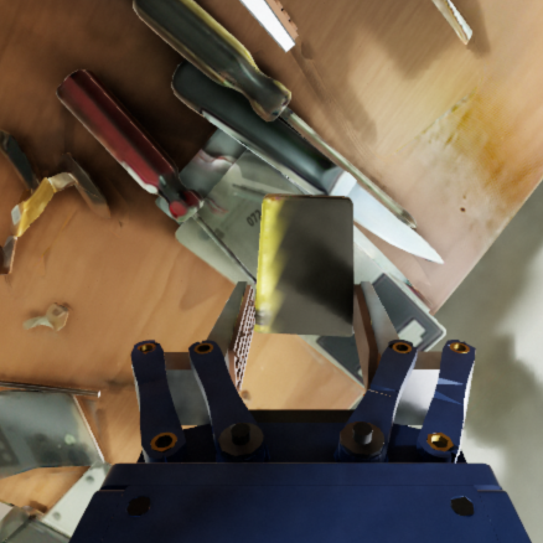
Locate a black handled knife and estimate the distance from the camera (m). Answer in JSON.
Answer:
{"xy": [306, 156], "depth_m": 0.213}

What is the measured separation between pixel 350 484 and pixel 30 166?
224 mm

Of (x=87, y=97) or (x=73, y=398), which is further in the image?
(x=73, y=398)

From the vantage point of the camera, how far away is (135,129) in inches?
8.38

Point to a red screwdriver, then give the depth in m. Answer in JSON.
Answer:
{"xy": [146, 159], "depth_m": 0.214}

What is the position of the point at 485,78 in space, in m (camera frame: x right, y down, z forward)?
(0.105, -0.094, 0.205)

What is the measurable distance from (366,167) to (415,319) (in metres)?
0.093

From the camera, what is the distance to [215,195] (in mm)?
234

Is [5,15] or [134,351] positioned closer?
[134,351]

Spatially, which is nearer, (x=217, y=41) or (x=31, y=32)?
(x=217, y=41)

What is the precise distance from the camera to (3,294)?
271 mm

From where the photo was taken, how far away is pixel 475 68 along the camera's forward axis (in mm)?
204

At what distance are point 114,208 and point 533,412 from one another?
0.426 m

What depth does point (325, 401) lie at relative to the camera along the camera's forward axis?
287 millimetres

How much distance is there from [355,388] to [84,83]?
225mm

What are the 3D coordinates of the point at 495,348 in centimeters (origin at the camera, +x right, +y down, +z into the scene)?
(27.0, 9.3, 51.7)

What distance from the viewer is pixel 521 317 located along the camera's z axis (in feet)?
1.622

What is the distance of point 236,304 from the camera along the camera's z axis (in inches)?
7.16

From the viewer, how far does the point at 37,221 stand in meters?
0.252
